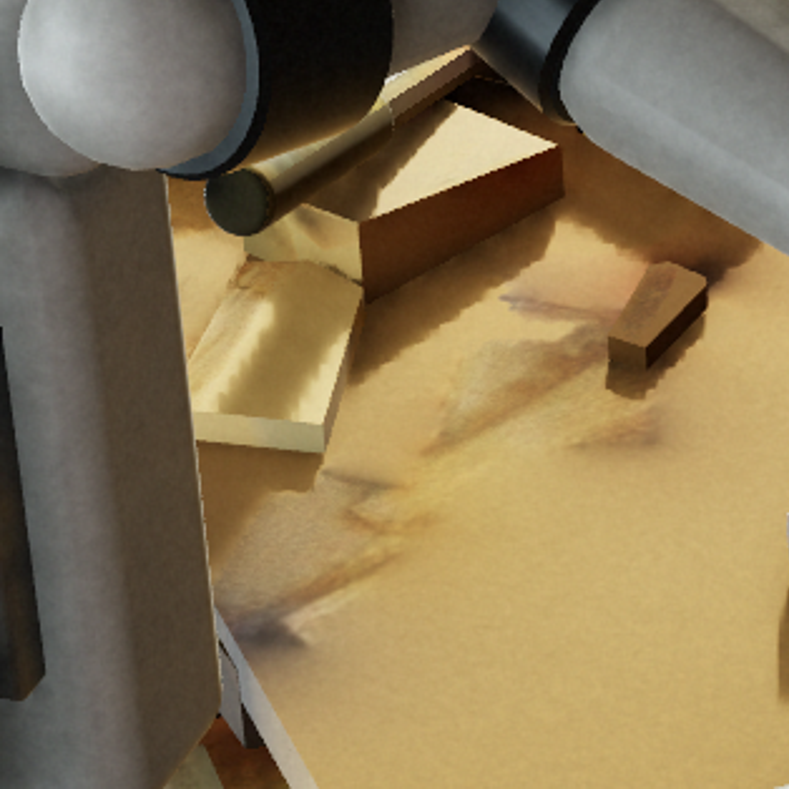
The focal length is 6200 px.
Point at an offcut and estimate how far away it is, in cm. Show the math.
Location: (260, 365)
Endpoints: (204, 334), (346, 377)
Apparent span = √((346 − 204)² + (377 − 334)²) = 148 px
True span ≈ 6.5 cm
Distance = focal length × true span ÷ apparent span = 6200 × 6.5 ÷ 148 = 272.3 cm
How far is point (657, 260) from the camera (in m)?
2.678
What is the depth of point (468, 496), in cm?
254.1
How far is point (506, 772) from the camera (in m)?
2.392
